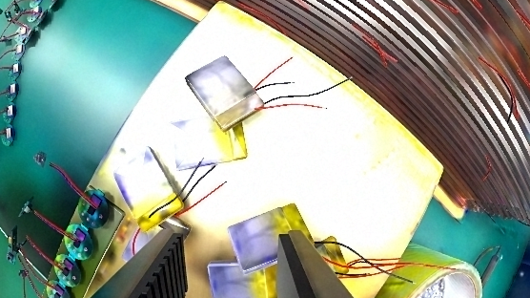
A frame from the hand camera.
**Question:** Looking through the wrist camera, do I go up or down to face the silver battery near <235, 97> head-on?
**Answer:** up

**Question:** How far left/right, up/down and in/out from the fingertips is pixel <275, 191>?
**Answer:** right by 0.017 m / up by 0.016 m / forward by 0.031 m

**Question:** Of pixel <17, 247> and pixel <221, 194>, which is nearer to your fingertips?
**Answer:** pixel <221, 194>

**Question:** How far is the silver battery near <235, 97> displaced sideways from the gripper fingers?
**Answer:** right by 0.001 m

